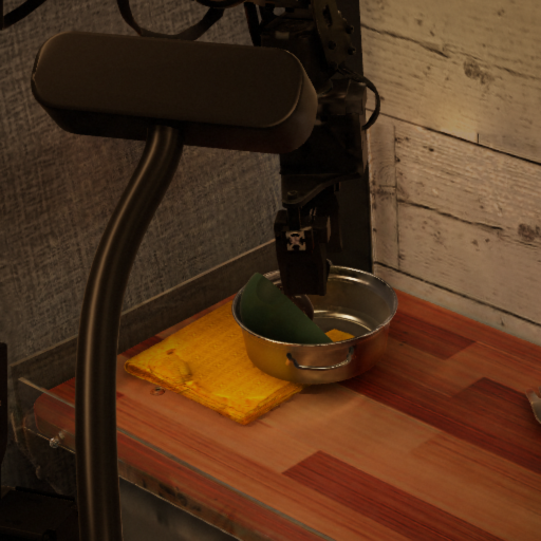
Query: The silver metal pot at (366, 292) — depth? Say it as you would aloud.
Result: one thousand one hundred seventy-seven millimetres
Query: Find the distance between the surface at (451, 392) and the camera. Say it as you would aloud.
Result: one thousand one hundred twenty millimetres
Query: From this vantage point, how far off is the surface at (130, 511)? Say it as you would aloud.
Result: one thousand one hundred twenty-nine millimetres
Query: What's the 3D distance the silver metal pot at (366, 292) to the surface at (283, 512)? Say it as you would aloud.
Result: one hundred ninety-seven millimetres
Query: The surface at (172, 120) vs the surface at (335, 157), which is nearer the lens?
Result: the surface at (172, 120)
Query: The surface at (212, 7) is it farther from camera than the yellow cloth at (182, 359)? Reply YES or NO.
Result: NO
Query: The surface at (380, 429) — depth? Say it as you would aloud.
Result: one thousand ninety-one millimetres
